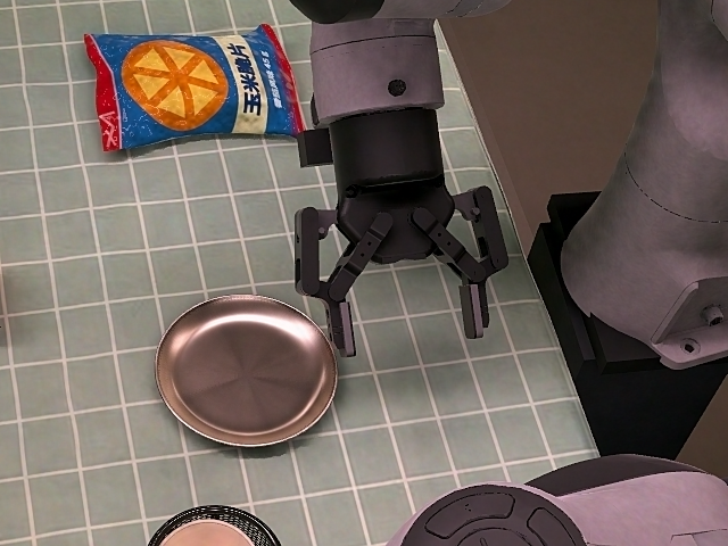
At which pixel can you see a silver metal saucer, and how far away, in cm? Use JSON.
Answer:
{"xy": [248, 365], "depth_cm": 114.4}

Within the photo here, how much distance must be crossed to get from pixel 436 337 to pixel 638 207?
0.193 m

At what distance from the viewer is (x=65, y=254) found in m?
1.186

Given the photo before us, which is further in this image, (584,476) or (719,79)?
(719,79)

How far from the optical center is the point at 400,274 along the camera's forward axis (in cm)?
121.7

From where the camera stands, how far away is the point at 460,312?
1.202 metres

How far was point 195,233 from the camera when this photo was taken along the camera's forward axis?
1215 millimetres

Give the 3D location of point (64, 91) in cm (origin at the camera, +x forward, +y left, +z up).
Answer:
(128.7, 25.9, 15.7)

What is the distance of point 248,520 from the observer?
3.164 feet

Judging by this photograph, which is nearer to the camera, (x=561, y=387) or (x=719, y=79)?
(x=719, y=79)

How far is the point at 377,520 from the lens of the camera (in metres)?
1.083

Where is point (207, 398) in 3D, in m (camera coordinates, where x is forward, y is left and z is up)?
(1.121, 0.118, -0.095)

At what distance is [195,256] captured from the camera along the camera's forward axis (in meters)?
1.201

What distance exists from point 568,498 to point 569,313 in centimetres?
67.2

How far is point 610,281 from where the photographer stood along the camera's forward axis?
1173 millimetres

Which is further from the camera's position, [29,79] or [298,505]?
[29,79]

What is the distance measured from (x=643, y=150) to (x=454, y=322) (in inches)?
8.45

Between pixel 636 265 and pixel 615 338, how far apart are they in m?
0.070

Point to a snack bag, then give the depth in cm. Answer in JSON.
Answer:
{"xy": [249, 87], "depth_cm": 126.1}
